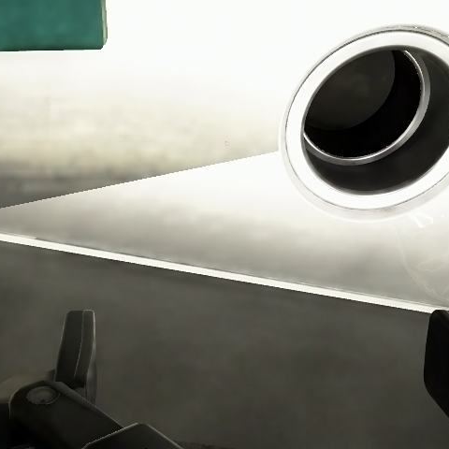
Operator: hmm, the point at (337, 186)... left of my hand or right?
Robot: right
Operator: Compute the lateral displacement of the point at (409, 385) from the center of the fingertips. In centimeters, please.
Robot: 11.5 cm to the right
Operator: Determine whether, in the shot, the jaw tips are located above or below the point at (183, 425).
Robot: above
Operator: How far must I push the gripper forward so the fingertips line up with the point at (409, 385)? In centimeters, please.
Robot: 14.0 cm
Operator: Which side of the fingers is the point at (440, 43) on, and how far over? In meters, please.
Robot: 0.129 m to the right
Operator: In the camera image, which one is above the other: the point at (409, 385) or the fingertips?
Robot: the fingertips
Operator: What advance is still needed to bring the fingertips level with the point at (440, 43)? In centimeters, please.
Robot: 18.6 cm
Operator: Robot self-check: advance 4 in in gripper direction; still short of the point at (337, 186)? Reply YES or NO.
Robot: YES
